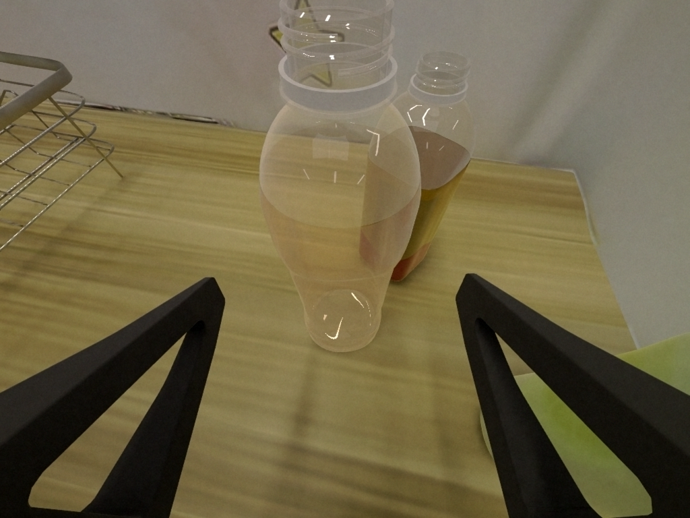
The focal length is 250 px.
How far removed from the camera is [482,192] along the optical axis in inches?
12.54

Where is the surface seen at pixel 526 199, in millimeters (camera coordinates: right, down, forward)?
(225, -74, 312)

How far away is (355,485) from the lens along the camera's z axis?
0.167 metres

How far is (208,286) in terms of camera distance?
3.39 inches

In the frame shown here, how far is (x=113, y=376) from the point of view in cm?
5.2

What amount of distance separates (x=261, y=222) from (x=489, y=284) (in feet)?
0.857

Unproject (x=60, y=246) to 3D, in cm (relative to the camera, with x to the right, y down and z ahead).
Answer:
(-30.8, -1.4, 27.3)

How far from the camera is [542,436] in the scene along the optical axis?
68mm

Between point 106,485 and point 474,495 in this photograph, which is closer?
point 106,485

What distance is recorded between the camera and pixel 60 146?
1.219 ft

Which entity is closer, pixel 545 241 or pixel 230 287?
pixel 230 287

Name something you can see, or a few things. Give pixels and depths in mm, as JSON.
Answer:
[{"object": "silver wire dish rack", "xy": [42, 88], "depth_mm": 230}, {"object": "orange drink bottle", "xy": [310, 173], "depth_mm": 69}]

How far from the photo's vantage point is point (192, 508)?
16.1cm

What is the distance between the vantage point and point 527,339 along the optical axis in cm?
5.9

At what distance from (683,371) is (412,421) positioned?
0.150m

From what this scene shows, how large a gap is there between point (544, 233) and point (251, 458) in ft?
1.149

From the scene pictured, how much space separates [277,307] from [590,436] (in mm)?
212

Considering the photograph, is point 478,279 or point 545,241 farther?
point 545,241
